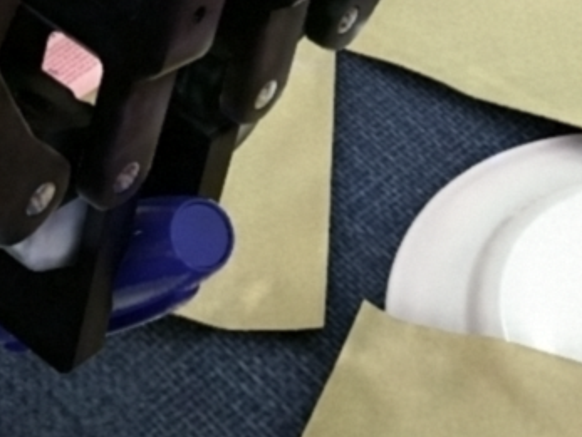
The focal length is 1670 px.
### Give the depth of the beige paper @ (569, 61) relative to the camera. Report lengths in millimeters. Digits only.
604

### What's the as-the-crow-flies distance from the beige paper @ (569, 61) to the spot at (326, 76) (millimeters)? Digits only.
92

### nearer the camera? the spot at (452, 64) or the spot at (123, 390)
spot at (123, 390)

